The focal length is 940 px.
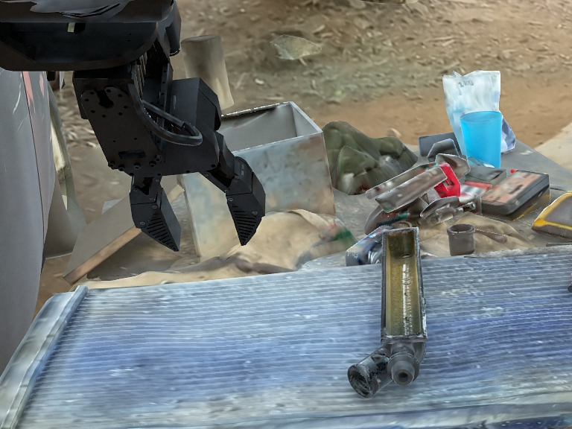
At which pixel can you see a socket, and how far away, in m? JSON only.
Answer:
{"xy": [459, 237], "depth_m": 1.207}

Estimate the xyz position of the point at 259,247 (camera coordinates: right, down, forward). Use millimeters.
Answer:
(-36, 45, 1284)

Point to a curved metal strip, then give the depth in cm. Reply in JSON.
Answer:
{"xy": [428, 209], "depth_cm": 129.4}

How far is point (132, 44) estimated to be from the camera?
63.4 cm

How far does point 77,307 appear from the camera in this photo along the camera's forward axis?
1.106 m

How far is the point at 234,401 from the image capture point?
88.5 cm

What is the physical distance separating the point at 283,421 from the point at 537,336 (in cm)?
26.3

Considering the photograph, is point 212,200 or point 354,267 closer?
point 354,267

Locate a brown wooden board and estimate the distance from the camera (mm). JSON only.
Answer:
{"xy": [116, 232], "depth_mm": 1343}

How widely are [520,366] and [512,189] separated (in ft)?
1.747

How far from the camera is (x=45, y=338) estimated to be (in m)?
1.030

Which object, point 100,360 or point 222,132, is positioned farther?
point 222,132

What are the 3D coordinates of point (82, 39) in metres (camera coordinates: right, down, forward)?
(-0.137, -0.118, 0.636)

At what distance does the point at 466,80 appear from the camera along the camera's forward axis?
166.0 centimetres

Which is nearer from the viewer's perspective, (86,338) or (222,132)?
(86,338)

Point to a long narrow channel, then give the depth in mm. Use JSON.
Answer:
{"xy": [406, 267], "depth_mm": 1078}

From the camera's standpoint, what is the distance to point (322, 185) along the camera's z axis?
1.345 m

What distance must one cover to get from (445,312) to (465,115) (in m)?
0.640

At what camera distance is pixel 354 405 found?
85.5cm

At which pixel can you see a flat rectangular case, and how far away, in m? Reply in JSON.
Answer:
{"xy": [532, 193], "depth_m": 1.354}

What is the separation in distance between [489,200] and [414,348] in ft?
1.809

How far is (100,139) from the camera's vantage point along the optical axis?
2.244 ft
